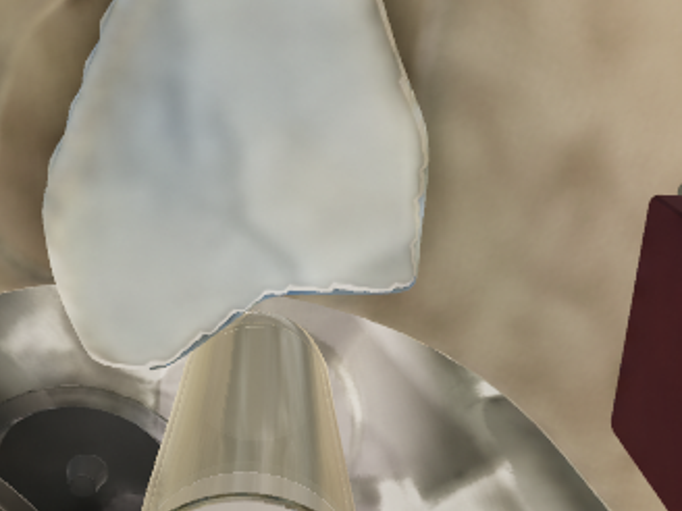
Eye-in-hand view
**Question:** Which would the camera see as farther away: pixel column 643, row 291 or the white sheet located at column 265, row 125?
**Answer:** The white sheet located at column 265, row 125.

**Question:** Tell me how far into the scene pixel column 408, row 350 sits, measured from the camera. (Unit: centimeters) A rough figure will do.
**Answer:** ~34 centimeters.

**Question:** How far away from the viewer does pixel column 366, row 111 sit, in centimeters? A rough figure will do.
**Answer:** ~11 centimeters.

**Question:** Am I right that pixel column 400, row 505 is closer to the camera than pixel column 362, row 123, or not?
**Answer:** No.

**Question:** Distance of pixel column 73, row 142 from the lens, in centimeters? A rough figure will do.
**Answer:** ~11 centimeters.

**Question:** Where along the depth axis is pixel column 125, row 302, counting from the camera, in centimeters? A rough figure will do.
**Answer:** ~12 centimeters.

